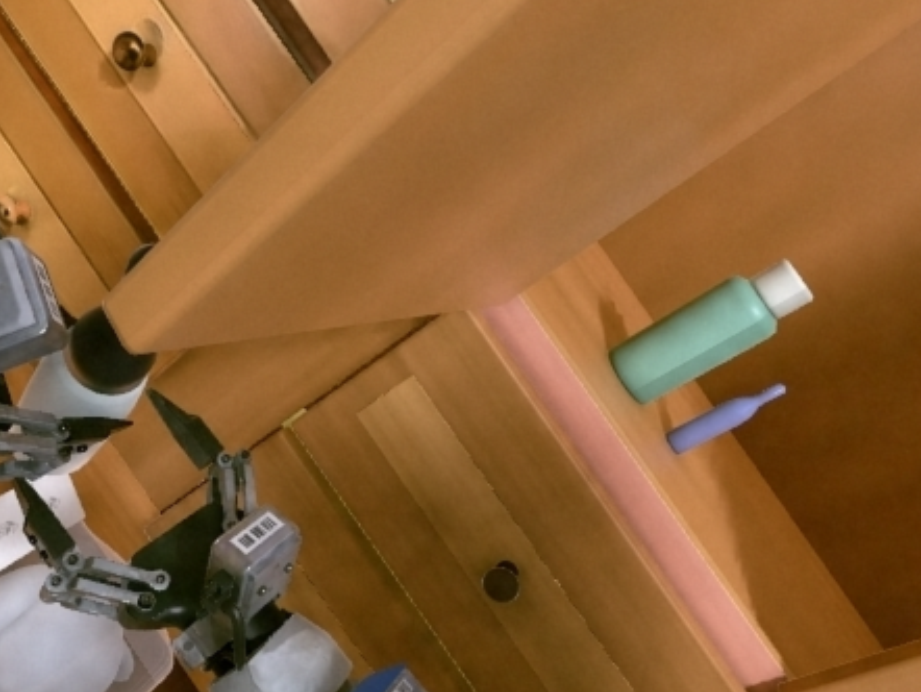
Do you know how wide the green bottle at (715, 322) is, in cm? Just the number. 6.1
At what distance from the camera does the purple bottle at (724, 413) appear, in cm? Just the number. 67.7
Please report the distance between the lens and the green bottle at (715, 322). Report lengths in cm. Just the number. 64.2
